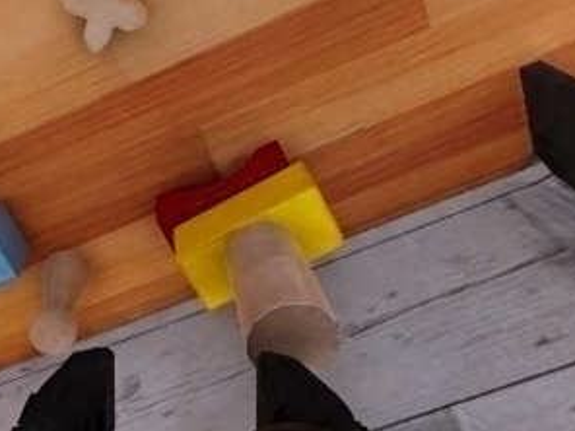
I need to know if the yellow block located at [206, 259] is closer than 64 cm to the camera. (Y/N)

Y

